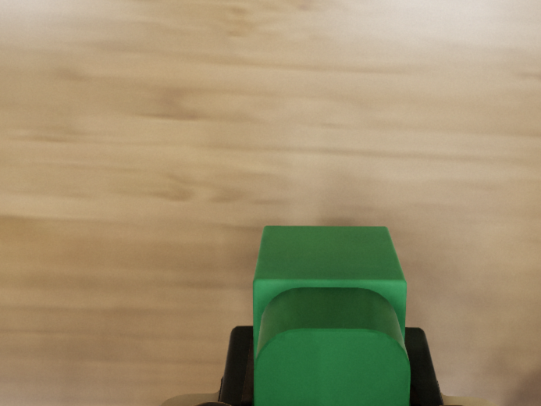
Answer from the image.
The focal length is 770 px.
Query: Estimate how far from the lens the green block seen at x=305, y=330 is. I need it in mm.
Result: approx. 135 millimeters
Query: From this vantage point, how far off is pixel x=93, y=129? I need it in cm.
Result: approx. 22.1 centimeters
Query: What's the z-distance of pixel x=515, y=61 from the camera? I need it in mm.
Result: approx. 211 millimeters
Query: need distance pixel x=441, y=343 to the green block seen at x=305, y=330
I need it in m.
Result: approx. 0.109 meters
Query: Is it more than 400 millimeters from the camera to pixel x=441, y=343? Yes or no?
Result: no
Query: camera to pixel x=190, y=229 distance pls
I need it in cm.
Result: approx. 22.7 centimeters
